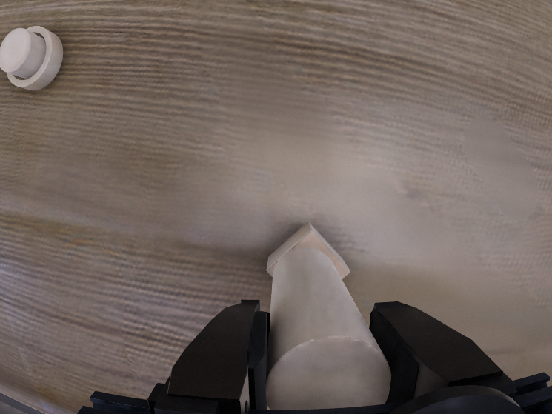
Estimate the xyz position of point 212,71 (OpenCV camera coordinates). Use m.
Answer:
(-0.036, -0.077, 0.190)

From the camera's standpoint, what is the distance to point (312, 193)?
197 mm

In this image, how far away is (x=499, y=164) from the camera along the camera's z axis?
0.193 metres

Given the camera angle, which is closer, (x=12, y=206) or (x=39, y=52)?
(x=39, y=52)

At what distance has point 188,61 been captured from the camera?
0.190 meters

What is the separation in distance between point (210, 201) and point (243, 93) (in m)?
0.063

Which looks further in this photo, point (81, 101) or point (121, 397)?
point (81, 101)

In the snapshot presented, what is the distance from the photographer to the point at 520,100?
0.188 meters

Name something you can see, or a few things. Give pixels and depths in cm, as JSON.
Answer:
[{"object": "light wooden ring", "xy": [50, 67], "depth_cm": 18.0}, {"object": "short light wooden cylinder", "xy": [22, 43], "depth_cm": 16.0}]

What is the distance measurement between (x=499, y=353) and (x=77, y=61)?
34.9 cm

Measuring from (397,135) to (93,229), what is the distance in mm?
190

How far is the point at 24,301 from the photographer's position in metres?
0.209

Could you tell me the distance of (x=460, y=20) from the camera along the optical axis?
0.183 metres

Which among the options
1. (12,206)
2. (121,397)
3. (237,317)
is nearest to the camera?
(121,397)

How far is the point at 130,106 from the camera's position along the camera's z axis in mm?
193

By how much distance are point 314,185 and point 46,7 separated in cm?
22.2

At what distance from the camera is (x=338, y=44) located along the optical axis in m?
0.187

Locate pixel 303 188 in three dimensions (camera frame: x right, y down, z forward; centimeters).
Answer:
(1.5, -1.0, 19.7)
